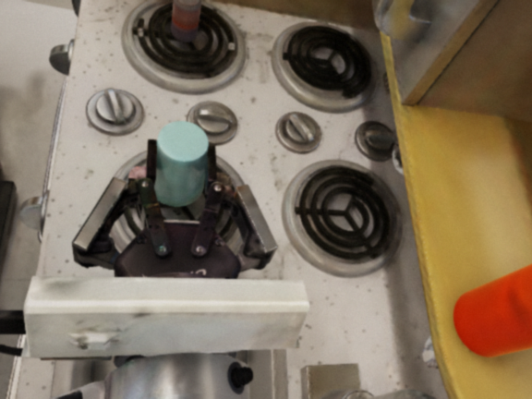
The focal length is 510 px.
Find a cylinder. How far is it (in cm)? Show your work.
Location: (183, 24)
Endpoints: (171, 19), (198, 21)
Apparent size = sqrt((198 - 171)^2 + (21 - 19)^2) = 27 px
Real size ≈ 2.7 cm
Depth = focal length * real size / apparent size = 510 * 2.7 / 27 = 51.0 cm
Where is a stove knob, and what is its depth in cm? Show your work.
Location: (121, 113)
Endpoints: (98, 98), (131, 117)
Apparent size = sqrt((131 - 98)^2 + (117 - 98)^2) = 38 px
Real size ≈ 3.5 cm
Depth = focal length * real size / apparent size = 510 * 3.5 / 38 = 47.0 cm
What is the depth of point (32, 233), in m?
0.967
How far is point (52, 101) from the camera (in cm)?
109.4
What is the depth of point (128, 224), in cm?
45.3
